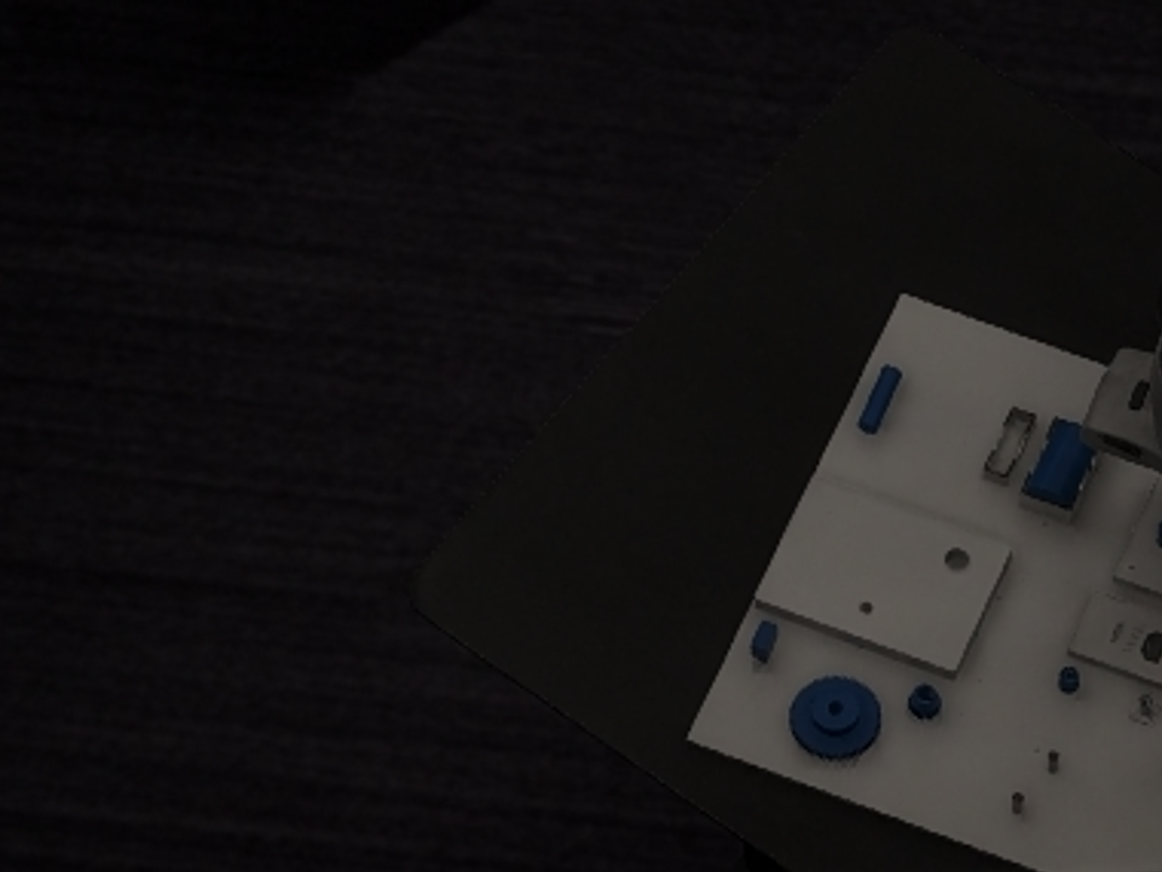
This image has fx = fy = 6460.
Does the width of the large blue disc gear @ (833, 711) exceed 0.03m? yes
